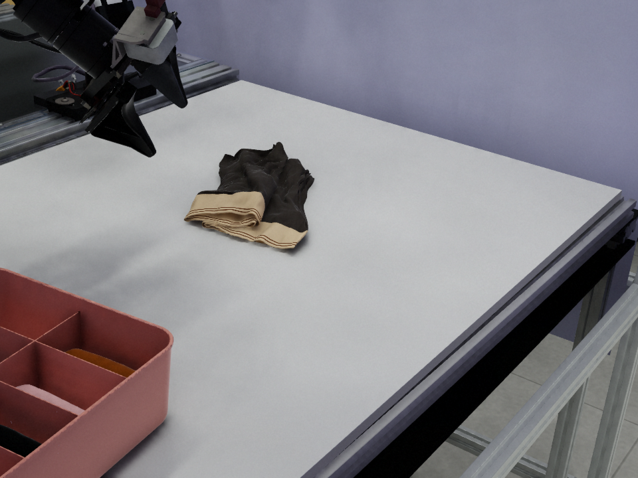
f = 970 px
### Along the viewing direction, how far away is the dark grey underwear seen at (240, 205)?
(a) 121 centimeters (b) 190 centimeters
(a)

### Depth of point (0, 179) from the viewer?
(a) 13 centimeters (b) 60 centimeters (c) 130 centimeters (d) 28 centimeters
(c)

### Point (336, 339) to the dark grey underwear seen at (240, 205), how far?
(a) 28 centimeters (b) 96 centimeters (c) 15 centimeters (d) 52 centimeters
(a)

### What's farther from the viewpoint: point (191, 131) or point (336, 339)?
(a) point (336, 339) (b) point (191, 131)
(b)

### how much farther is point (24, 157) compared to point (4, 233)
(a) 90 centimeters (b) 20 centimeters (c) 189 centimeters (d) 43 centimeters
(b)

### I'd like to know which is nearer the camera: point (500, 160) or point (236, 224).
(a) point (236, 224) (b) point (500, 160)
(a)

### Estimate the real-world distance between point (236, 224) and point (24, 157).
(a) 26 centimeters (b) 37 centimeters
(b)

